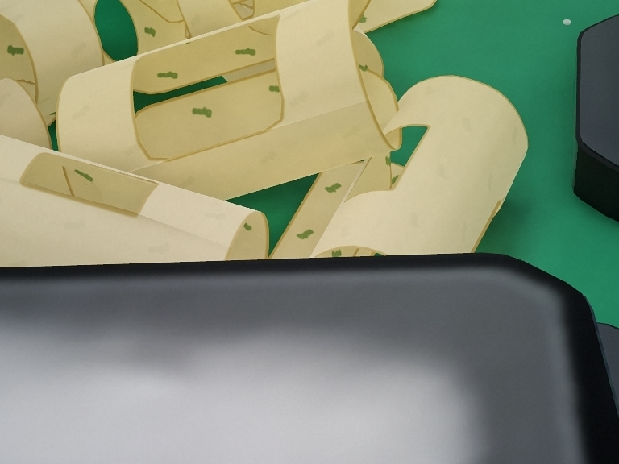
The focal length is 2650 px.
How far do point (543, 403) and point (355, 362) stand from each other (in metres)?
0.035

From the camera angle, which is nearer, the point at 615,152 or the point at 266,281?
the point at 266,281

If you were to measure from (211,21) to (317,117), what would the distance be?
58mm

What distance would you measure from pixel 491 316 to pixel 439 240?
0.227 meters

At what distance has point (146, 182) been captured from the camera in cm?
72.3

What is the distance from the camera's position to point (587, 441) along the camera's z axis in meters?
0.466

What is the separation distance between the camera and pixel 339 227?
71.8 centimetres

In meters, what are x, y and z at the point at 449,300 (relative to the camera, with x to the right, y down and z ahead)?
(0.026, 0.013, 0.499)

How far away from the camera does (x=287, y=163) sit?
74.6 centimetres

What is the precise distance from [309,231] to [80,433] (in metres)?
0.313

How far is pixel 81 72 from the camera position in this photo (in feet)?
2.662

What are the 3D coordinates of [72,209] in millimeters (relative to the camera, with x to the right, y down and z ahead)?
(-64, -6, 714)

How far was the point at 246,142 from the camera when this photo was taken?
74.1cm

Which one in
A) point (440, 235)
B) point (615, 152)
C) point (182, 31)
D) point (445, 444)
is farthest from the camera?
point (182, 31)

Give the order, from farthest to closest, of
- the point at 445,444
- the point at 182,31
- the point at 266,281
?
1. the point at 182,31
2. the point at 266,281
3. the point at 445,444

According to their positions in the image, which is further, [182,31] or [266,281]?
[182,31]

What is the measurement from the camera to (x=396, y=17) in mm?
874

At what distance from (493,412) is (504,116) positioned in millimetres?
306

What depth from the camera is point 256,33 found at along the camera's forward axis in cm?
77.0

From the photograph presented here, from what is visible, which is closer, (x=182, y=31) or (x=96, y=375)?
(x=96, y=375)

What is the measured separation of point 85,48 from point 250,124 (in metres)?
0.060

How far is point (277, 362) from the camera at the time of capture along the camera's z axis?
48.3 cm

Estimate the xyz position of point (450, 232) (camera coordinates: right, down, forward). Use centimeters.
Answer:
(3.9, 0.0, 72.7)
